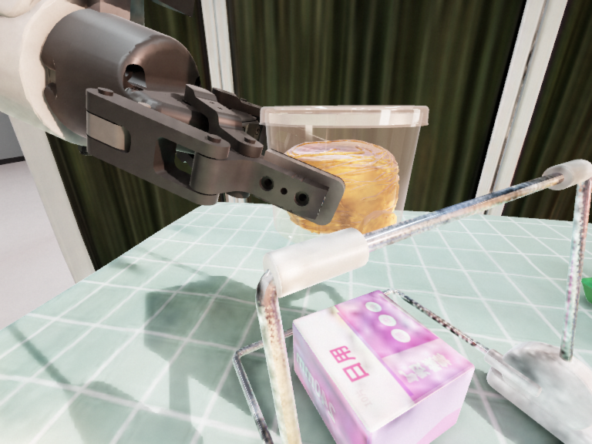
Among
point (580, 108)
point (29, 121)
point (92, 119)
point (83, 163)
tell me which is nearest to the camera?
point (92, 119)

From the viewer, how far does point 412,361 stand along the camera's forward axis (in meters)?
0.131

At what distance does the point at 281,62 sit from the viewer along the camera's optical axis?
59.6cm

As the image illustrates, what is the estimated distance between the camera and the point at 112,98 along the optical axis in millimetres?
103

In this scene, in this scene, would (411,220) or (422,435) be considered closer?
(411,220)

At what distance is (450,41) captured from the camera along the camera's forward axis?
50.9 cm

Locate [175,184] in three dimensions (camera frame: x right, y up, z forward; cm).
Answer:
(-4.6, 1.4, 10.4)

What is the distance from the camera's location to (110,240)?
85.0 centimetres

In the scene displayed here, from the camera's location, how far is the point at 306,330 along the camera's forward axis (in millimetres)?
150

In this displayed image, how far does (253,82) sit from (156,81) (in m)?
0.539

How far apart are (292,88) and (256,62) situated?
0.327ft

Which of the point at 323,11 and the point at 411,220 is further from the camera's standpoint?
the point at 323,11

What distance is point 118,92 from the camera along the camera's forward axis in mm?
131

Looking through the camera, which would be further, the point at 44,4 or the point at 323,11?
the point at 323,11

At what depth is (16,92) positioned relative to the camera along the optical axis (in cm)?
14.0

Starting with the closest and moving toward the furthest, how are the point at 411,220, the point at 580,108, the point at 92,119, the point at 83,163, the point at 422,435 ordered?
the point at 411,220 → the point at 92,119 → the point at 422,435 → the point at 580,108 → the point at 83,163

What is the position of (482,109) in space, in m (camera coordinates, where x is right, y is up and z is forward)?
(0.369, 0.223, 0.537)

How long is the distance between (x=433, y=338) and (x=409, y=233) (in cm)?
10.8

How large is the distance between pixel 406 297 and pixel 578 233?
0.378 feet

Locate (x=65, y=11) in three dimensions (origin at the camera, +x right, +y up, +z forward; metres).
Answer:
(-0.118, 0.107, 0.139)

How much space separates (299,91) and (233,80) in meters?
0.160

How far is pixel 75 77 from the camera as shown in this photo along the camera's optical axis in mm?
134

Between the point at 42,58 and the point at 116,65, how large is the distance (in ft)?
0.136
